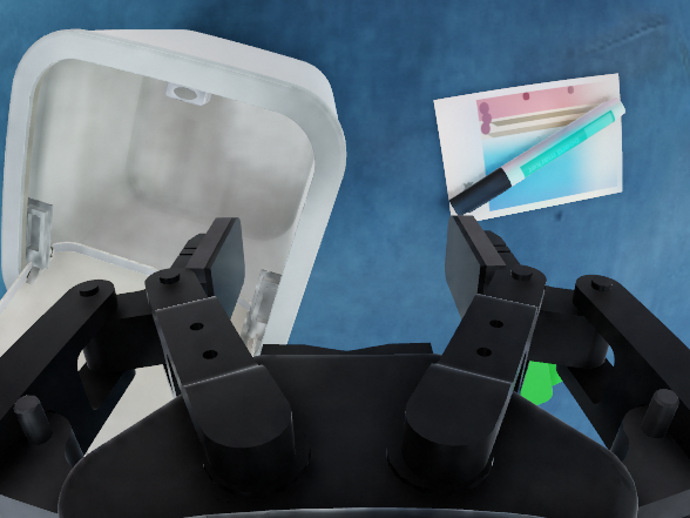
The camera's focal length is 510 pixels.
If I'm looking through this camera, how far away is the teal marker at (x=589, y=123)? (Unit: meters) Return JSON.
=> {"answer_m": 0.321}
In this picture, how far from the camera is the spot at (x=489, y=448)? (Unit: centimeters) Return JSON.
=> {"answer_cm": 6.2}
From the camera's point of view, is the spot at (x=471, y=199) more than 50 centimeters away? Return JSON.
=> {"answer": false}
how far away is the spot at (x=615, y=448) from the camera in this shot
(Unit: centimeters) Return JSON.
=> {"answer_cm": 7.8}
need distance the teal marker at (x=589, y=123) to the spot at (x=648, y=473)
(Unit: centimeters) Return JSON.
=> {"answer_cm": 31.1}
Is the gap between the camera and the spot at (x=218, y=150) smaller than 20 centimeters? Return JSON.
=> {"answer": false}
